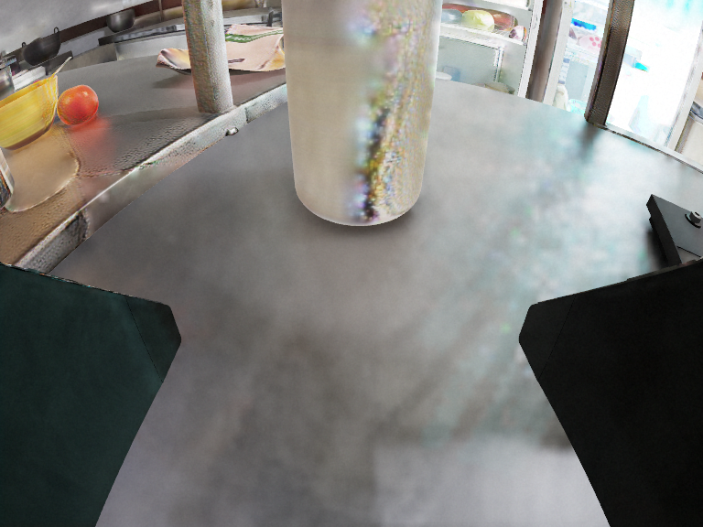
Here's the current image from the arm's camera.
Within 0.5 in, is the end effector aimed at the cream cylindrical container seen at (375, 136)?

Nope.

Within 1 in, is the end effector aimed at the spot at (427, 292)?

Nope.

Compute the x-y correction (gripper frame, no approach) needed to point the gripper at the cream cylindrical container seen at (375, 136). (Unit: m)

0.011 m to the right and 0.020 m up.

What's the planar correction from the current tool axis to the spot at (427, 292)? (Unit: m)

0.034 m to the right and 0.041 m down.

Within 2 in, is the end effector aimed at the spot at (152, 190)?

Nope.

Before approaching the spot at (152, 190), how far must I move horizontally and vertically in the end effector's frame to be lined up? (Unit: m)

0.134 m to the left and 0.018 m down.

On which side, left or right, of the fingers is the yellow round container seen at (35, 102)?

Left.

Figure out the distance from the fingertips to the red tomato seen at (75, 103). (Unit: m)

0.382 m.

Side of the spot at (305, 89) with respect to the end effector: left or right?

Left.

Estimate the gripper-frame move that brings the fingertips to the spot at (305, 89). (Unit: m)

0.019 m to the left, 0.041 m up and 0.092 m forward.

